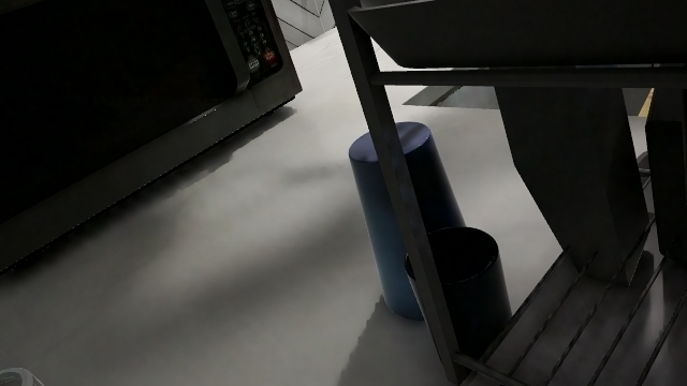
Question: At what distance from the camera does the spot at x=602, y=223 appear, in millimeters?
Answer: 316 mm

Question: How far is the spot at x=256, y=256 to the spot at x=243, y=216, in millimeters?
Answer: 103 mm

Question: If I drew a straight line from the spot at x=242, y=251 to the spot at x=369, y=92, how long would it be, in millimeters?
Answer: 379 mm

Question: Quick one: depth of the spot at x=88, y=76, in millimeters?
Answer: 670 mm

